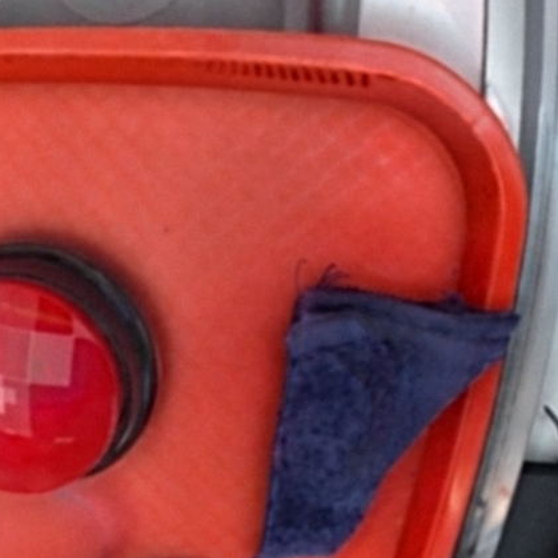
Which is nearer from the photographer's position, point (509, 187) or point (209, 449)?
point (509, 187)

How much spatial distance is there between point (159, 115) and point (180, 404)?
0.098m

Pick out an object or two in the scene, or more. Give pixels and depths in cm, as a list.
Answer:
- red button (33, 321): 16.3 cm
- dark blue cloth (409, 373): 18.7 cm

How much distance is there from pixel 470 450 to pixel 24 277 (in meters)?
0.160

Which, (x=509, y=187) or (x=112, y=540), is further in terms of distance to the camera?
(x=112, y=540)

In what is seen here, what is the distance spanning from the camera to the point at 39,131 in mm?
183

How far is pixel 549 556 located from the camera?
230 millimetres

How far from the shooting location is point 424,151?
19.4 cm

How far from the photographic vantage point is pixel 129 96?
0.183m

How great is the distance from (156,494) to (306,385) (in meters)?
0.074

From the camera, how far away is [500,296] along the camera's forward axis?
0.632 feet

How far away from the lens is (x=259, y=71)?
0.176 metres

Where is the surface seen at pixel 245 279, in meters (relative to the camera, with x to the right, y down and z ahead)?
(-0.011, 0.000, 0.199)

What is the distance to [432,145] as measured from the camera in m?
0.194

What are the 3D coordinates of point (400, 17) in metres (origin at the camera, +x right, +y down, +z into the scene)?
(0.042, -0.086, 0.190)

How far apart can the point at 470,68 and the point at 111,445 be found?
17.3 cm

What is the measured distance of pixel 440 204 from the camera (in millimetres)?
199
